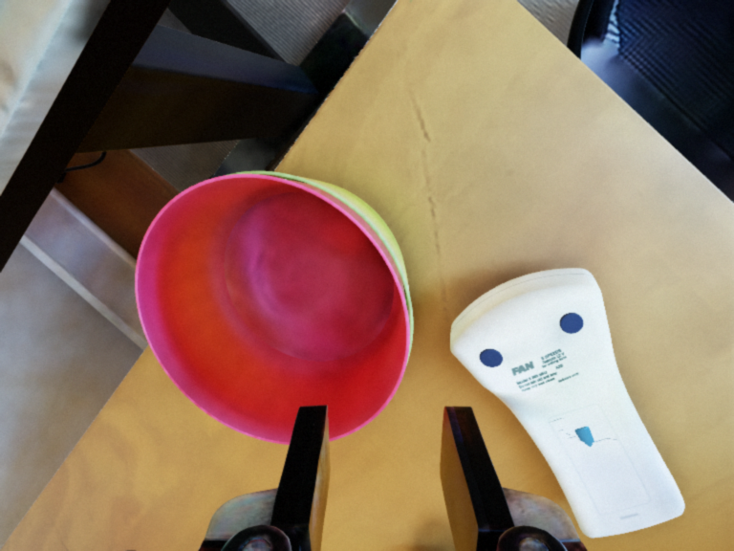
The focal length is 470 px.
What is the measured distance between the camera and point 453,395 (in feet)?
0.803

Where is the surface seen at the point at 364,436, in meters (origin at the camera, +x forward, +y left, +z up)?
(0.266, 0.001, -0.091)

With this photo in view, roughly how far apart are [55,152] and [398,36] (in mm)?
319

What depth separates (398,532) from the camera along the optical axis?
282 mm

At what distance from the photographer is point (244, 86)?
56.0 cm

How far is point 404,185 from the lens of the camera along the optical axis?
217 millimetres

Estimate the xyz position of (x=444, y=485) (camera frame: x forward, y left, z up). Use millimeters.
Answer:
(115, -19, -51)

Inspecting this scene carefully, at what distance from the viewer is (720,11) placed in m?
0.421

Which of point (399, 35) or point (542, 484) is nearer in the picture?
point (399, 35)

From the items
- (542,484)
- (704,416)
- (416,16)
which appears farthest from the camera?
(542,484)

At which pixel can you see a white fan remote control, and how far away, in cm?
(518, 325), 18.2 cm

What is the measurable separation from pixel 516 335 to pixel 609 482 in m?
0.089

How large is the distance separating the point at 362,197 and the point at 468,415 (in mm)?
134

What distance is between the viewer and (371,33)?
2.560 ft

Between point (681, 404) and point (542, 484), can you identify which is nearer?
point (681, 404)

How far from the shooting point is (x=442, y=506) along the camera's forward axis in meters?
0.268

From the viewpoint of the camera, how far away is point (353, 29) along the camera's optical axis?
30.89 inches

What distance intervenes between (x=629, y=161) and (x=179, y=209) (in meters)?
0.185
